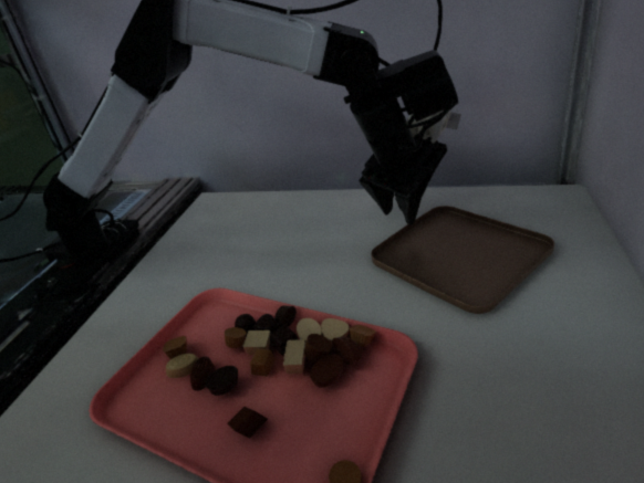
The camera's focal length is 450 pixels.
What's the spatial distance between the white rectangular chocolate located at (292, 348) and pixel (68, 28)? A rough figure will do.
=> 81 cm
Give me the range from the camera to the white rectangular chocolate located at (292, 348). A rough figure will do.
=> 51 cm
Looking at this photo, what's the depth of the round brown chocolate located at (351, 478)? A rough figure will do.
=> 38 cm
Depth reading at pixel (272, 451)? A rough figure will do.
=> 42 cm
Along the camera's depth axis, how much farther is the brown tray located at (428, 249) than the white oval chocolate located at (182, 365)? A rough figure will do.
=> 15 cm
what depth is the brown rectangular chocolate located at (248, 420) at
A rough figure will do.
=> 43 cm
